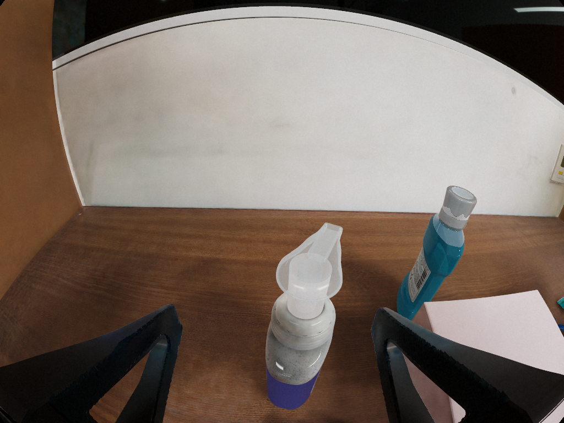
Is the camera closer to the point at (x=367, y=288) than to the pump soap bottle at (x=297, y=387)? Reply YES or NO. NO
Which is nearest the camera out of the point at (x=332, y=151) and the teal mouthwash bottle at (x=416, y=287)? I'd say the teal mouthwash bottle at (x=416, y=287).
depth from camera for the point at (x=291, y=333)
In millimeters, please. The point at (x=291, y=333) sits about 131 millimeters away.
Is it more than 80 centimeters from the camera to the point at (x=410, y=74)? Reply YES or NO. NO
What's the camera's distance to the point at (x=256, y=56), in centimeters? I'd estimate 32.9 centimeters.
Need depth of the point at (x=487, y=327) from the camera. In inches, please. The point at (x=487, y=327) sits about 5.6 inches away.
